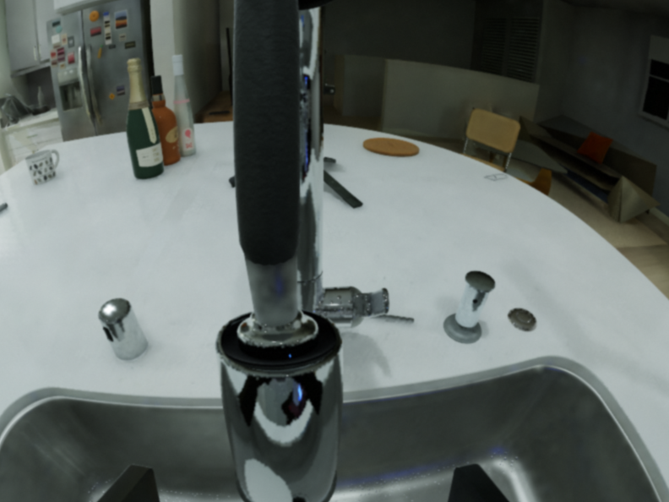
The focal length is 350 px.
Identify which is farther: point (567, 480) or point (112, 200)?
point (112, 200)

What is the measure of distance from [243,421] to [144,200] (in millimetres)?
759

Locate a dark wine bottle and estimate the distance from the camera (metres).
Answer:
[149,142], 0.761 metres

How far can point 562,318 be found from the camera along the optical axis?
44.1 cm

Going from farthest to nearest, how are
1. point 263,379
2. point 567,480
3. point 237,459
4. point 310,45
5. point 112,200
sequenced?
point 112,200 → point 567,480 → point 310,45 → point 237,459 → point 263,379

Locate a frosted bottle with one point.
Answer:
(183,103)

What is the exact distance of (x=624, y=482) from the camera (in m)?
0.262

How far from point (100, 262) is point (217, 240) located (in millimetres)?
213

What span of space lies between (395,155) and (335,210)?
1.365 ft

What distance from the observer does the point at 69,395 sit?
30.0cm

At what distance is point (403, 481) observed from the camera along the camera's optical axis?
0.451m

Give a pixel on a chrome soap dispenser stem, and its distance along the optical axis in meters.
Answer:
[480, 292], 0.371 meters

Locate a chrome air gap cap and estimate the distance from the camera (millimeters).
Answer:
(119,329), 317 millimeters

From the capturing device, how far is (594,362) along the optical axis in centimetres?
36.7

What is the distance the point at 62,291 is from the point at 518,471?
2.611ft

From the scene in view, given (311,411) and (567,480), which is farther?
(567,480)

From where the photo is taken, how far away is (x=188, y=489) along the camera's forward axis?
40.5 cm

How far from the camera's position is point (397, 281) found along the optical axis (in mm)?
502

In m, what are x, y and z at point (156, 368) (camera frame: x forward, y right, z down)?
(0.341, -0.198, 0.133)

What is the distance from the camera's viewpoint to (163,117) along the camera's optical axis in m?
0.812

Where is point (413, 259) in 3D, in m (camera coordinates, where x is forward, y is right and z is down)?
(0.553, 0.127, 0.013)
